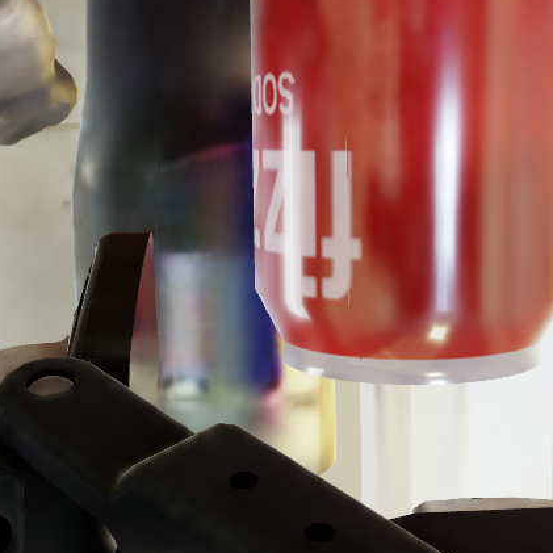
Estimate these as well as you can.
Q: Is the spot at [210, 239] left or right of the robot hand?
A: Left.
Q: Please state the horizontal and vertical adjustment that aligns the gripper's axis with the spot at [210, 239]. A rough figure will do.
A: Left: 4 centimetres / down: 7 centimetres.
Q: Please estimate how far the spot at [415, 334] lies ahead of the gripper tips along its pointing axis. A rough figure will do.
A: Around 3 centimetres.
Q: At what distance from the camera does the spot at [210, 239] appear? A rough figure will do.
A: Around 34 centimetres.
